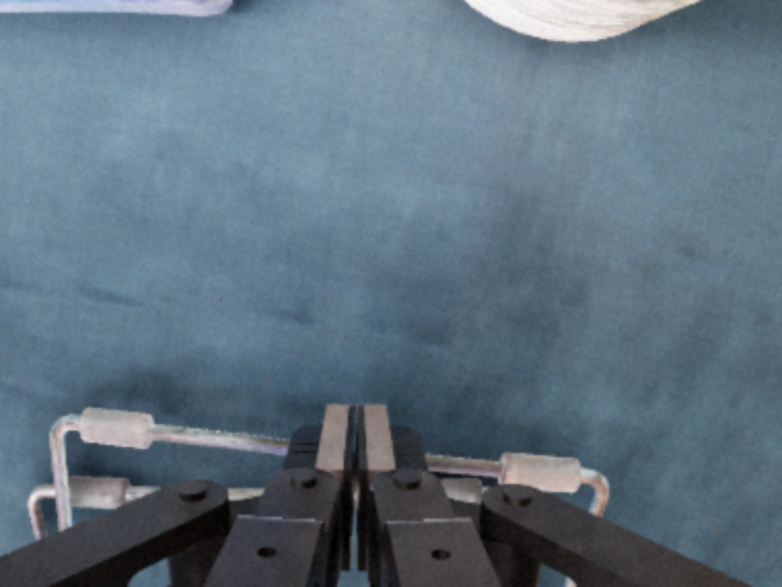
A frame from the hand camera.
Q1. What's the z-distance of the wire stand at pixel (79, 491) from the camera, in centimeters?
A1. Approximately 18.2 centimeters

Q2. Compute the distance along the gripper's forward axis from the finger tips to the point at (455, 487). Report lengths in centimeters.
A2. Approximately 2.2 centimeters

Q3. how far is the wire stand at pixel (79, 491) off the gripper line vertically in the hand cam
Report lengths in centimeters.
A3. Down by 2.2 centimeters

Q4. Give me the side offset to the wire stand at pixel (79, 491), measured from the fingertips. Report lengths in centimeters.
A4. Left by 7.9 centimeters

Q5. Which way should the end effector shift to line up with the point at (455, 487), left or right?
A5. Right

